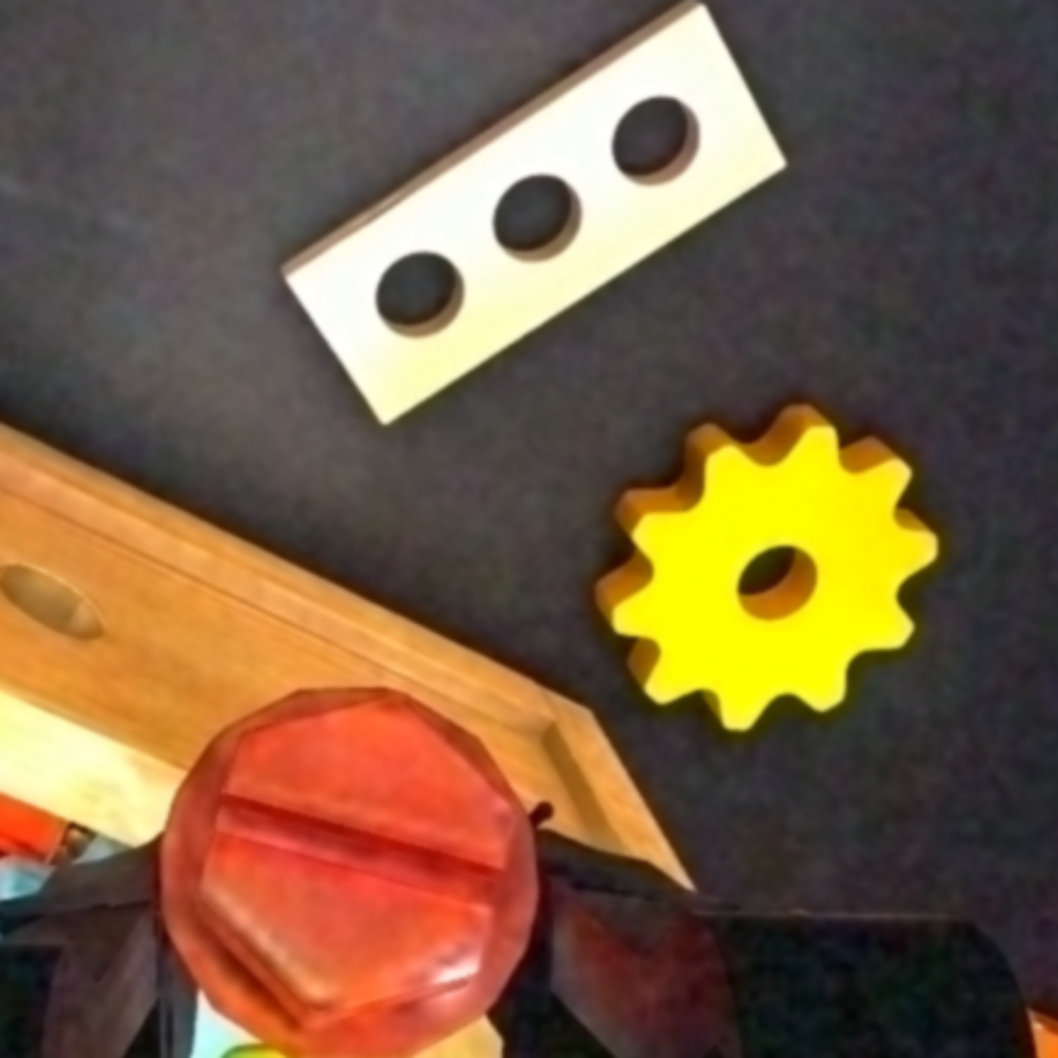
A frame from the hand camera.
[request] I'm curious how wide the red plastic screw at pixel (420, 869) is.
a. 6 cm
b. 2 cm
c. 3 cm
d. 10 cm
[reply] c
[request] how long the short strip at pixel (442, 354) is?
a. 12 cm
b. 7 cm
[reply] b
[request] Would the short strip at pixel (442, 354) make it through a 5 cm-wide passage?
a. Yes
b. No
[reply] a
